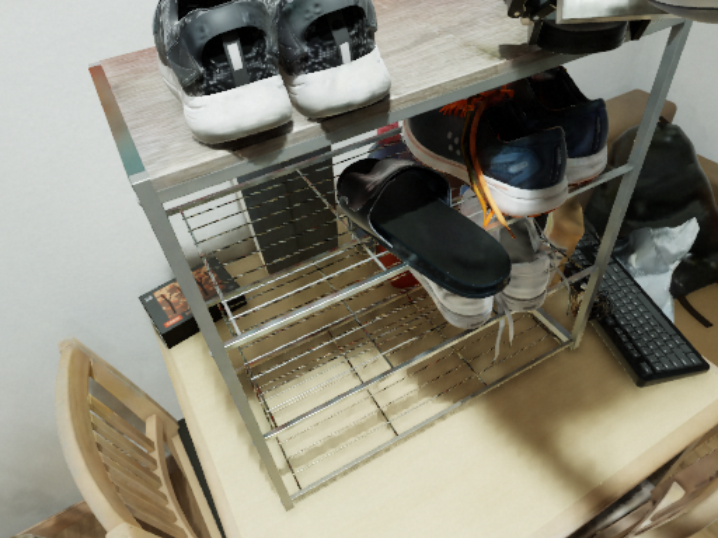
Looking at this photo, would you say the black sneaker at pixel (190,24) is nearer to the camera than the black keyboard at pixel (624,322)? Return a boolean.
true

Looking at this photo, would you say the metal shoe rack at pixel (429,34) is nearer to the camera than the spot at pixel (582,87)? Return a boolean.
true

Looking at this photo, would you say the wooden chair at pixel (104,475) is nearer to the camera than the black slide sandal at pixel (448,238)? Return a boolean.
false

